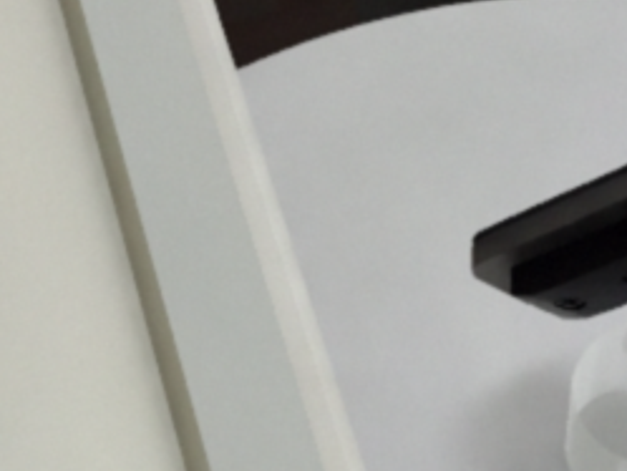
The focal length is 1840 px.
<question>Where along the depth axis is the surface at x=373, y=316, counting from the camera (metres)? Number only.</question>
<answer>1.066</answer>
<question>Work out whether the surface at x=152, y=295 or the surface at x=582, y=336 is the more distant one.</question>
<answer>surface at x=582, y=336</answer>
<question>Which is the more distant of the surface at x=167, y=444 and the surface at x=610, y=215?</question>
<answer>surface at x=610, y=215</answer>
